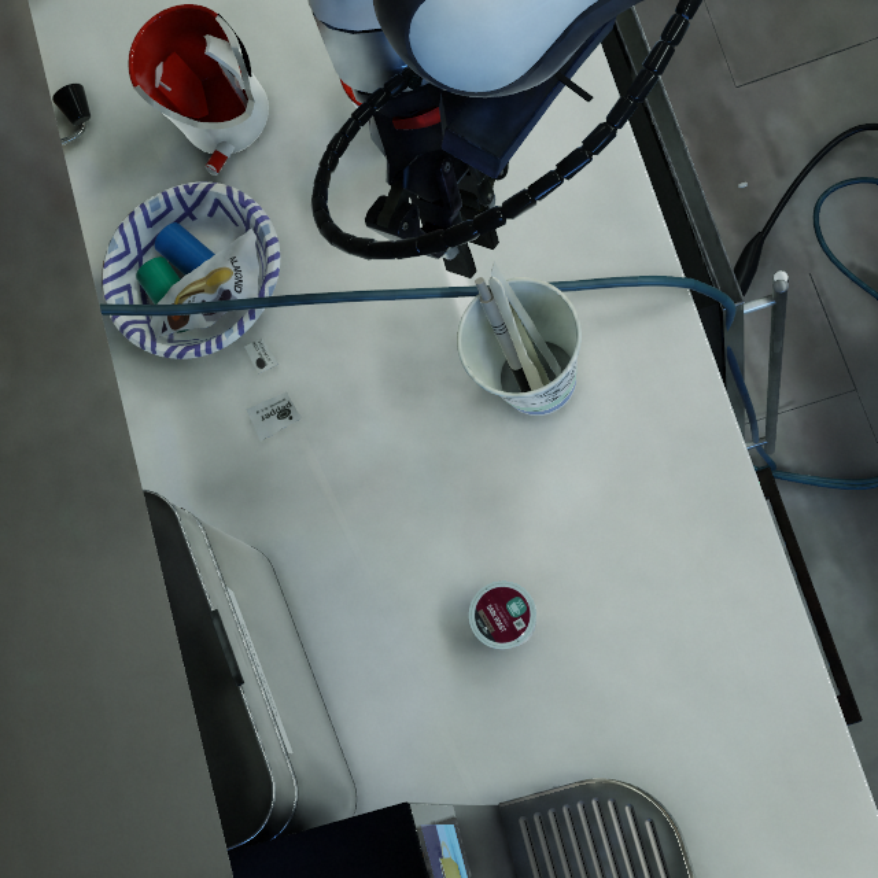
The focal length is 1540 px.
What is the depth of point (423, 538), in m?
1.192
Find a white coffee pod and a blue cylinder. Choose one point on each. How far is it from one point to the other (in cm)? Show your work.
White coffee pod: pixel (495, 613), depth ≈ 112.1 cm
Blue cylinder: pixel (184, 253), depth ≈ 125.3 cm
Gap across the image ≈ 37.3 cm
Depth gap = 125.3 − 112.1 = 13.2 cm
Total distance = √(gap across the image² + depth gap²) = √(37.3² + 13.2²) = 39.6 cm
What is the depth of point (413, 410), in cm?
121.8
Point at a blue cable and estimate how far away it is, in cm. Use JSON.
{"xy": [229, 305], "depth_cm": 111.5}
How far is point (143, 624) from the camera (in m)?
0.556
